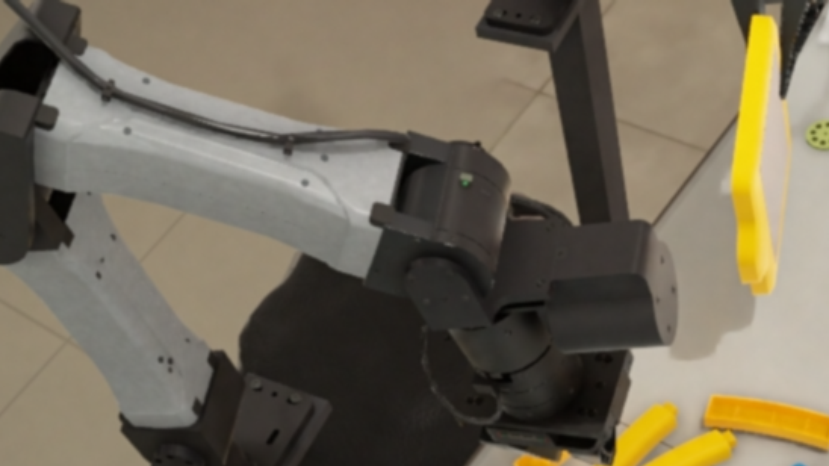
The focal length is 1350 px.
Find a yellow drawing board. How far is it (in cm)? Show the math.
Pixel: (751, 189)
Edges: (748, 282), (776, 27)
Apparent size = sqrt((776 - 748)^2 + (282 - 27)^2) = 257 px
True size ≈ 16.5 cm
Distance from the camera = focal length * true size / apparent size = 1350 * 16.5 / 257 = 86.7 cm
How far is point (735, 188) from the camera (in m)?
0.842
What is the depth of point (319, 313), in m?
1.390
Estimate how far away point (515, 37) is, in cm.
124.3
